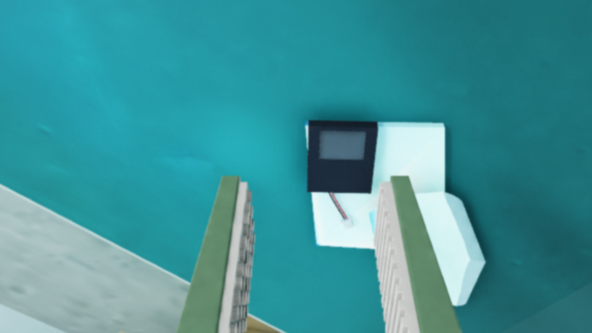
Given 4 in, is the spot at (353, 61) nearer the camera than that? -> No.
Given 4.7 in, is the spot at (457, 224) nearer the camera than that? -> No.
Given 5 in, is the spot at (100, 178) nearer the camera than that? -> No.
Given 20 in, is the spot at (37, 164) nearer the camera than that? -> Yes.
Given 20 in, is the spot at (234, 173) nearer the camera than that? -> Yes.
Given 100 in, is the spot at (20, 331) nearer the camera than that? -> Yes.
